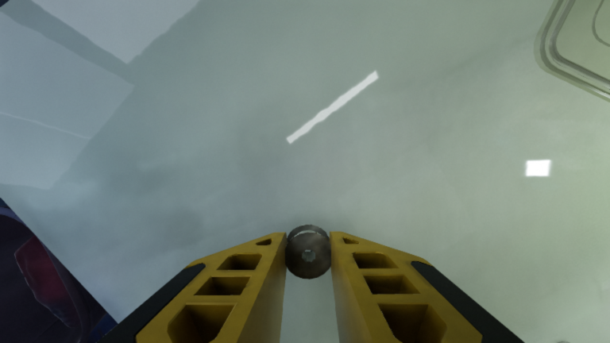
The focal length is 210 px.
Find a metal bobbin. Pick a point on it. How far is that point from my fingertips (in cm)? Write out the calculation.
Where the fingertips would meet: pixel (308, 242), depth ≈ 9.3 cm
Metal bobbin: pixel (312, 233), depth ≈ 8.6 cm
Forward = object depth - fingertip depth = 8.6 - 9.3 = -0.7 cm
Right of the fingertips ≈ 0.2 cm
Down from the fingertips ≈ -0.6 cm
Total distance = sqrt(forward^2 + right^2 + down^2) = sqrt((-0.7)^2 + 0.2^2 + (-0.6)^2) = 0.9 cm
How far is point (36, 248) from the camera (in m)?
0.49
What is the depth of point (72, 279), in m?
0.49
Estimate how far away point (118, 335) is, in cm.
3.8
